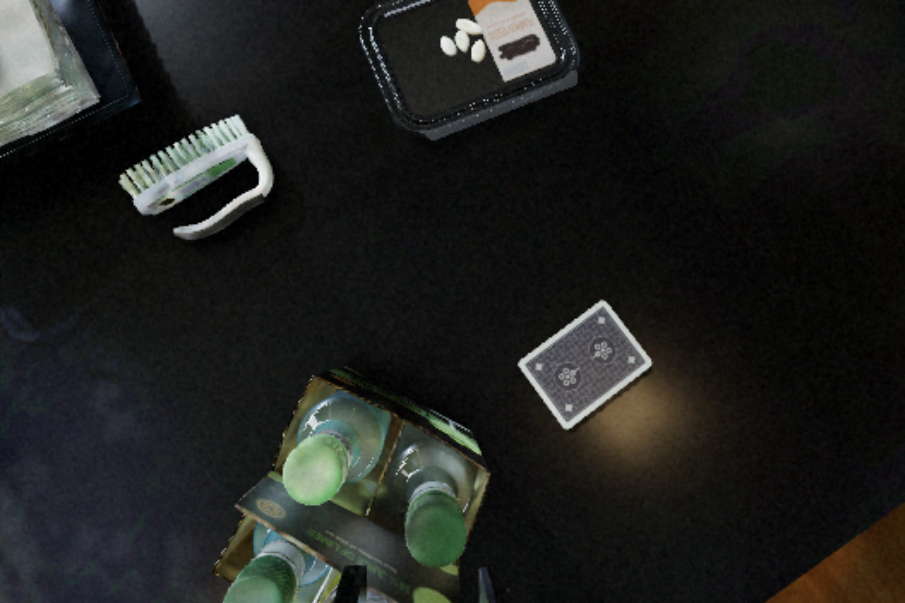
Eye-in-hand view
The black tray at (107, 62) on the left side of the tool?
yes
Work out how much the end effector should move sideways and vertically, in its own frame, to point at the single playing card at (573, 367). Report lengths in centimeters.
right by 11.9 cm, up by 5.9 cm
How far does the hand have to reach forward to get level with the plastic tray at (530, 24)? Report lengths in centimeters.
20.9 cm
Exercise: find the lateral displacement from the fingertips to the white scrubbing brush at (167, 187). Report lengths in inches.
left by 7.5 in
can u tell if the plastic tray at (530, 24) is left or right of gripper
right
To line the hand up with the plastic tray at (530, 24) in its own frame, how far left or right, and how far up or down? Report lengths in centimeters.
right by 9.6 cm, up by 35.5 cm
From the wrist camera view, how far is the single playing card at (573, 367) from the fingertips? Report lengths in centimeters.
23.8 cm
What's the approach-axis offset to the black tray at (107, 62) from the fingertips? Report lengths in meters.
0.166 m
